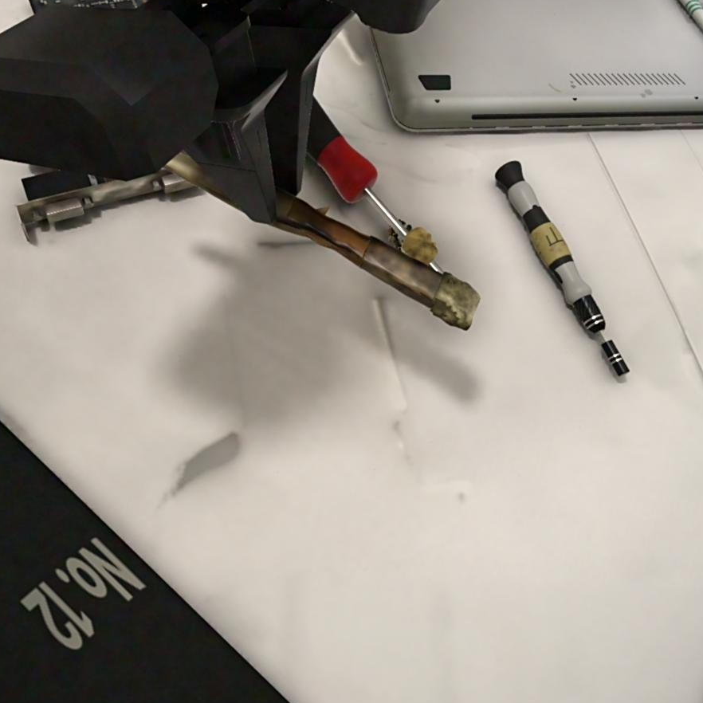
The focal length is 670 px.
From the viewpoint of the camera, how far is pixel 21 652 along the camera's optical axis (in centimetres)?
24.8

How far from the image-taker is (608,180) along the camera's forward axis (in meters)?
0.428

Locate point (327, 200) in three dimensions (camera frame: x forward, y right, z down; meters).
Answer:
(0.378, -0.014, -0.086)

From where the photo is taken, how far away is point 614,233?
0.410 meters

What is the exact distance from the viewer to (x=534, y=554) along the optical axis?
314 mm

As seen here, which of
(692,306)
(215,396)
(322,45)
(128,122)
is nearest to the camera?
(128,122)

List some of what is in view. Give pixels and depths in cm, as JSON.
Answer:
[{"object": "brown stick", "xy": [421, 280], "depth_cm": 27.8}]

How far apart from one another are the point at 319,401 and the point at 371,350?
0.040 m

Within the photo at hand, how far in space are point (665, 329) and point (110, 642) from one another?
327 millimetres

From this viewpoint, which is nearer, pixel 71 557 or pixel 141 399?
pixel 71 557

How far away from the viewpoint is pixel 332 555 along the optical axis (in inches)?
11.66

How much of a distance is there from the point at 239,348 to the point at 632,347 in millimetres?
218

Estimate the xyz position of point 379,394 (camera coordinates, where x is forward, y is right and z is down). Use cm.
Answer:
(33.4, 1.4, 2.1)

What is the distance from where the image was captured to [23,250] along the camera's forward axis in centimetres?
32.9

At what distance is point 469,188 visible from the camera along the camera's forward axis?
40.2 centimetres

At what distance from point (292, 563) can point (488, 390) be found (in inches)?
5.22

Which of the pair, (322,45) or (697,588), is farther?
(697,588)

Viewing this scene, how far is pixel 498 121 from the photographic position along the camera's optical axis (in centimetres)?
41.7
